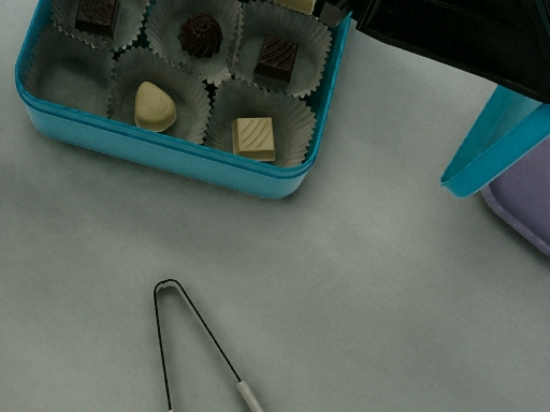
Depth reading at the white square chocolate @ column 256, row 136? The distance from the camera to the white square chocolate @ column 256, row 136 comes out to 20 inches.
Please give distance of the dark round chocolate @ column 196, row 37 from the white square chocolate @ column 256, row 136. The 3D distance between the dark round chocolate @ column 196, row 37 and the white square chocolate @ column 256, row 136 comes to 3 inches.
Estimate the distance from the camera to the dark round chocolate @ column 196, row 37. The dark round chocolate @ column 196, row 37 appears at a camera distance of 20 inches.
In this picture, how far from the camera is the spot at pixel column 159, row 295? From the lens, the spot at pixel column 159, row 295 is about 19 inches away.
